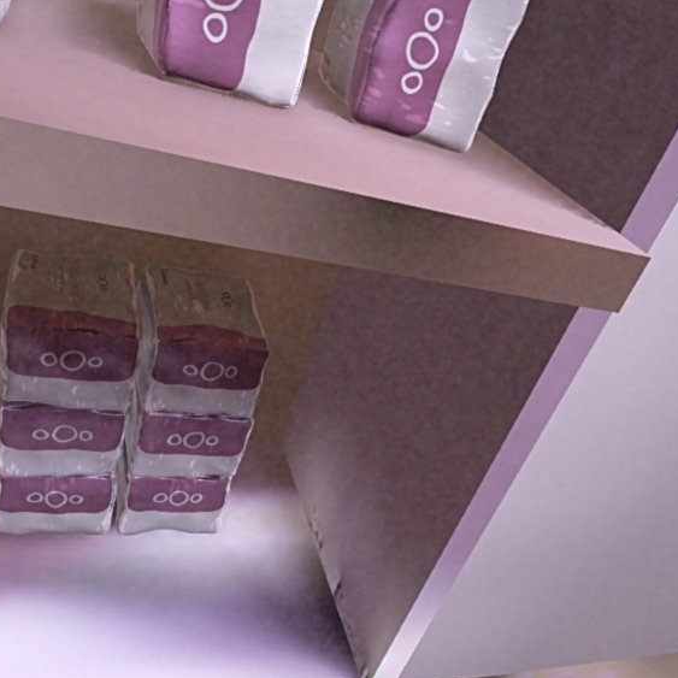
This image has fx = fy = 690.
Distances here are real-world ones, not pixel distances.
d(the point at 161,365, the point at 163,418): 4.2 cm.
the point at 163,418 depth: 45.2 cm.
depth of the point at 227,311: 47.2 cm.
